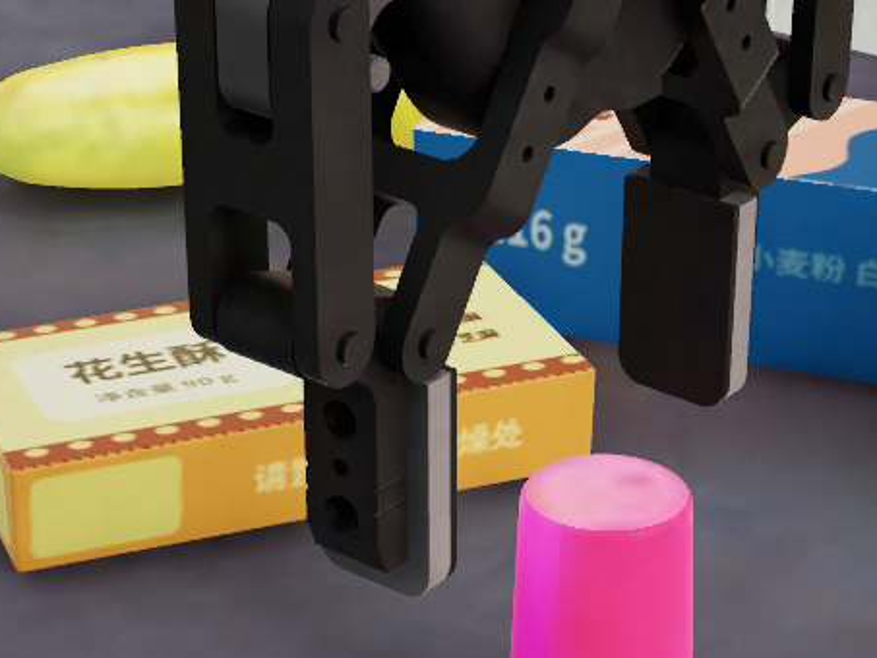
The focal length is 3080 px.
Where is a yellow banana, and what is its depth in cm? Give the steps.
Location: (91, 140)
Endpoints: (64, 60), (71, 187)
Apparent span = sqrt((71 - 64)^2 + (187 - 60)^2) = 127 px
Real span: about 3.1 cm
Distance = focal length * real span / apparent span = 3080 * 3.1 / 127 = 75.2 cm
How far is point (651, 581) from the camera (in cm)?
49.7
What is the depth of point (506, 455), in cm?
61.8
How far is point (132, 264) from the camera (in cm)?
71.9
